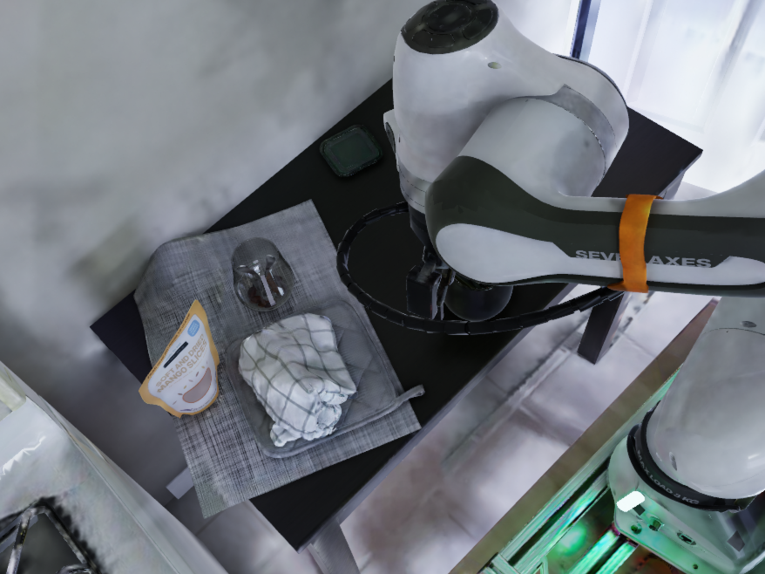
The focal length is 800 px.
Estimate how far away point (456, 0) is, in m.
0.582
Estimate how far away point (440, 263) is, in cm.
76.3
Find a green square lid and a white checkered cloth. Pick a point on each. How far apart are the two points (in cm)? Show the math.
Green square lid: at (366, 149), depth ≈ 138.1 cm
White checkered cloth: at (315, 370), depth ≈ 112.9 cm
Gap across the image ≈ 37.2 cm
Depth gap = 138.1 − 112.9 = 25.2 cm
Straight-line distance = √(gap across the image² + depth gap²) = √(37.2² + 25.2²) = 44.9 cm
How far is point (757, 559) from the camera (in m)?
0.919
